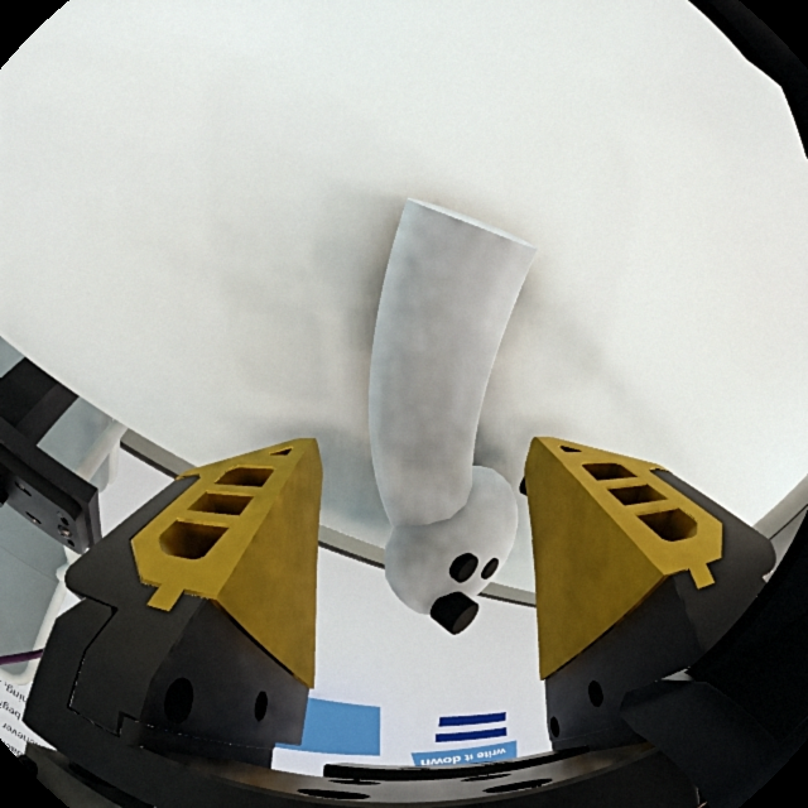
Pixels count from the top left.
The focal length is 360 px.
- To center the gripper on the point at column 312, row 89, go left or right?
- Left
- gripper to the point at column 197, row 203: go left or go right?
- Left
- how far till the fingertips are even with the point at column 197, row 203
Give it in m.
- Around 0.019 meters
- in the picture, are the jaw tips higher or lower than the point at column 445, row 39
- Lower
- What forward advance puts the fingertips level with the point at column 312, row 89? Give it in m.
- Around 0.019 meters
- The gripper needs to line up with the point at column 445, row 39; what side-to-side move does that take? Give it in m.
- 0.003 meters right
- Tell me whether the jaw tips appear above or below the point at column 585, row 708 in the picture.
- Above
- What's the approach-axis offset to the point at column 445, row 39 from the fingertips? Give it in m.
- Around 0.020 meters
